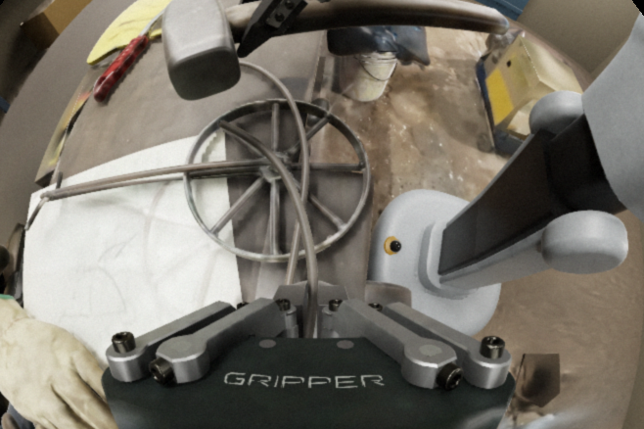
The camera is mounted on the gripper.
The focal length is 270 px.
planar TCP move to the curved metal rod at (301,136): 1 cm to the left / 10 cm up.
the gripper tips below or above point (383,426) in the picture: Above.
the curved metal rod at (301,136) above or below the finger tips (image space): Above.
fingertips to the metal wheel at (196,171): 10 cm to the left / 8 cm up / 6 cm forward.
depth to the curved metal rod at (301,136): 22 cm.
